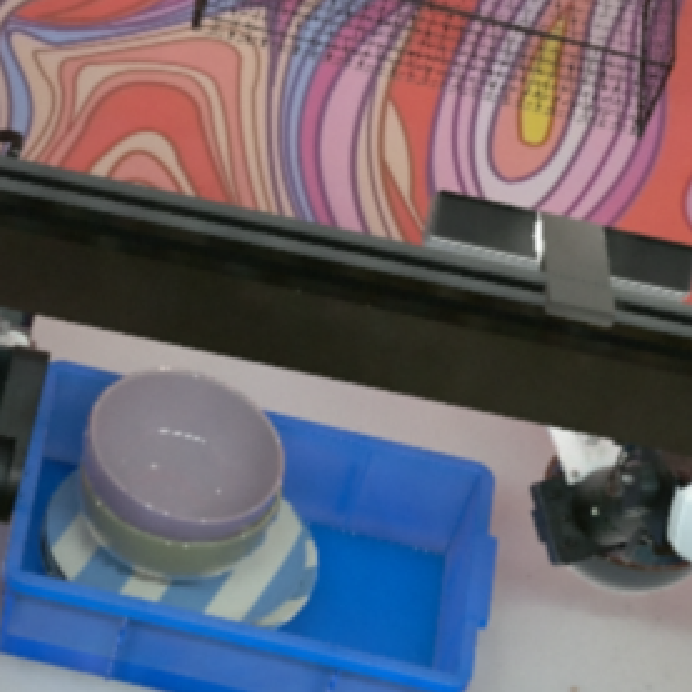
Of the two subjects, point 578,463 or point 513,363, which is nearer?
point 513,363

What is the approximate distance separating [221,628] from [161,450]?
0.18 meters

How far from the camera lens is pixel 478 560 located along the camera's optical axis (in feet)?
14.87

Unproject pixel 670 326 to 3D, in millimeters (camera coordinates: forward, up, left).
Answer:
(3473, 12, -191)

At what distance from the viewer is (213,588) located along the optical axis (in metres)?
4.51

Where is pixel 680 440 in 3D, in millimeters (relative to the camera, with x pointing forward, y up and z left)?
(3528, -57, -200)

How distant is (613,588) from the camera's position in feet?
14.72

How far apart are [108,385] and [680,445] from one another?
111.2 centimetres

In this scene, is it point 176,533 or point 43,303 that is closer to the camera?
point 43,303

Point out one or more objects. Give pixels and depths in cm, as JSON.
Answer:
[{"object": "greyish purple bowl", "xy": [153, 423], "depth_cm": 453.9}, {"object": "light green bowl", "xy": [203, 555], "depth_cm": 444.6}]

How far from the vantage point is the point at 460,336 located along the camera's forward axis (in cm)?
348.0

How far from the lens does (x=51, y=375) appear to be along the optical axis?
456.1cm

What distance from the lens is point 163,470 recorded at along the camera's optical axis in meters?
4.53

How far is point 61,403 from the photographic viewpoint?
4591 mm

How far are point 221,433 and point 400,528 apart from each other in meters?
0.19

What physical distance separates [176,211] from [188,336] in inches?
3.32

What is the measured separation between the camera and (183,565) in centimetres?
445.2
